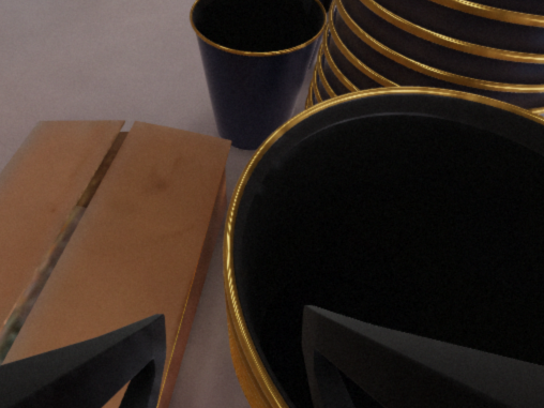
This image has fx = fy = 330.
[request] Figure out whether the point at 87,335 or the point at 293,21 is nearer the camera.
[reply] The point at 87,335
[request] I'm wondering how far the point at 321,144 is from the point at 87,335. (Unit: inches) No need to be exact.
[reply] Approximately 13 inches
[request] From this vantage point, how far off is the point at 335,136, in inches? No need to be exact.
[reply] Approximately 10 inches
